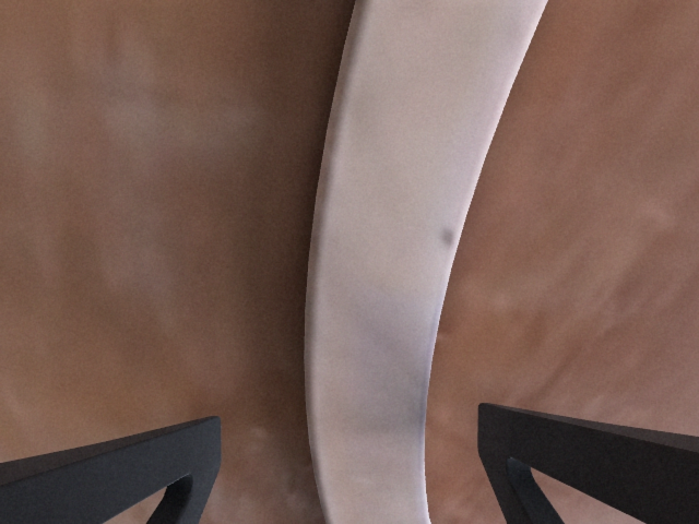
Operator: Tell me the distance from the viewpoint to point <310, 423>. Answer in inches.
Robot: ~3 inches.
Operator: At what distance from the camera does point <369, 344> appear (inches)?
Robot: ~3 inches.
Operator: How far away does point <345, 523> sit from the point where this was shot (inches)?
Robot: ~4 inches.
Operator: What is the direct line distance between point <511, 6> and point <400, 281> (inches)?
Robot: ~2 inches.
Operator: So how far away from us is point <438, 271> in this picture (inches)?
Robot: ~3 inches.
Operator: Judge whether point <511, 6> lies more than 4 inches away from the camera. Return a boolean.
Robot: False
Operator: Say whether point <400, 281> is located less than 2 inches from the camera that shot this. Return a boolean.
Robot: False
